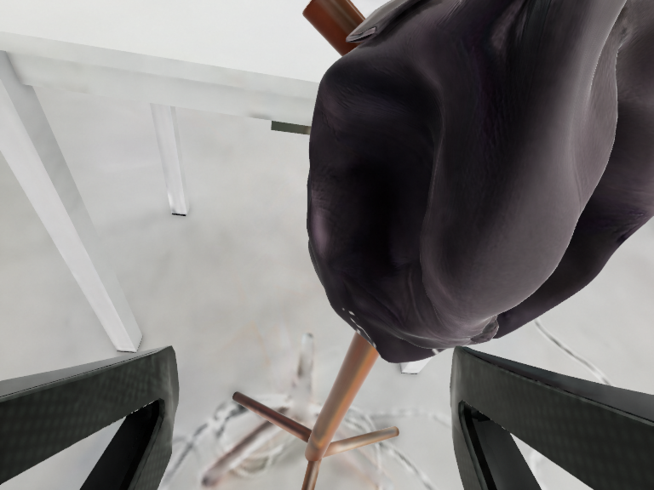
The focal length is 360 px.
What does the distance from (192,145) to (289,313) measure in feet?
2.999

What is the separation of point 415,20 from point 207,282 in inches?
41.28

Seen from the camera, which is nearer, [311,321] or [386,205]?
[386,205]

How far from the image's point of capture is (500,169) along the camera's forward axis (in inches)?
3.52

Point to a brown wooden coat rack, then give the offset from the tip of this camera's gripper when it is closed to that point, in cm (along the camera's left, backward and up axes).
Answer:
[318, 447], offset (1.1, -50.6, -30.4)

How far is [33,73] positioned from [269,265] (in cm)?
79.1

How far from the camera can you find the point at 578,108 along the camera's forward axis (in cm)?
8.3

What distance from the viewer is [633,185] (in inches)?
5.07

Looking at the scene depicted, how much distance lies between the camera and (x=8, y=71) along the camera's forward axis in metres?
0.406

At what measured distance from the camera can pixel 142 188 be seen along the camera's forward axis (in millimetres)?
1290

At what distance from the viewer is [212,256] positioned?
1133 millimetres

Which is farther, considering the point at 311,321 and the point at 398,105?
the point at 311,321

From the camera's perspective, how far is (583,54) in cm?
7.5

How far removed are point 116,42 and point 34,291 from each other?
88.7 centimetres

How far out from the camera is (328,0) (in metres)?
0.149

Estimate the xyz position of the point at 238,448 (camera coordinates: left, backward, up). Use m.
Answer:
(0.194, -0.786, -0.450)

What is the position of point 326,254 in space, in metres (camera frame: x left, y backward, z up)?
(0.000, -0.176, -0.005)

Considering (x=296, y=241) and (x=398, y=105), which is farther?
(x=296, y=241)
